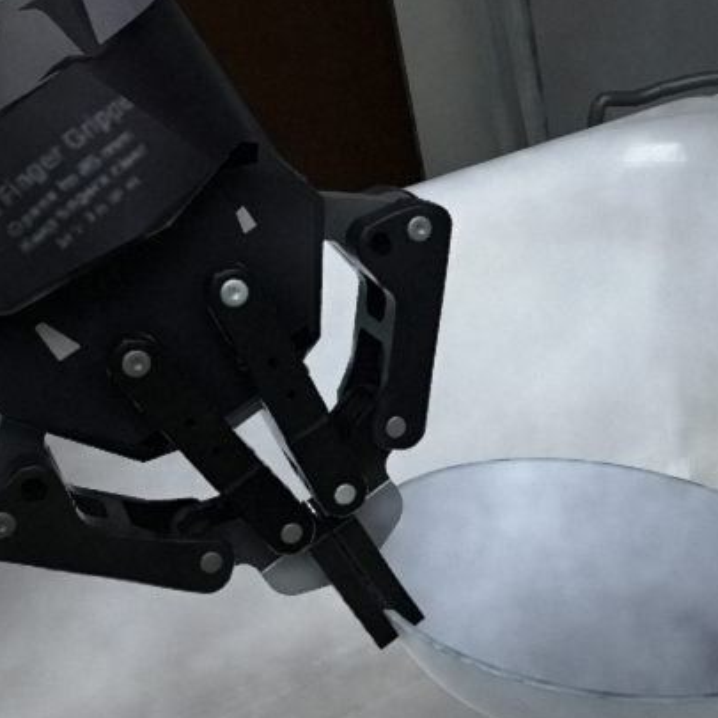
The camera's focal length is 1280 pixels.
### Does the camera see the white bowl @ (584,614) from a shorter distance than the dark cord @ (616,100)? Yes or no?
Yes.

### Give me the difference in range between the surface at (421,23) and the surface at (348,468), the first being farther.
It's 171.8 cm deeper.

### Measure the white bowl @ (584,614) to the surface at (128,337), straight line.
approx 17.9 cm

### need distance the dark cord @ (616,100) to the surface at (438,66)
Roughly 132.4 cm.

### What's nearer the camera in this picture, the surface at (128,337) or the surface at (438,66)?
The surface at (128,337).

### Let me check the distance from the surface at (545,121) to the surface at (619,676).
Roughly 153.7 cm.

### i need the depth for the surface at (422,525)
The depth is 38.6 cm.

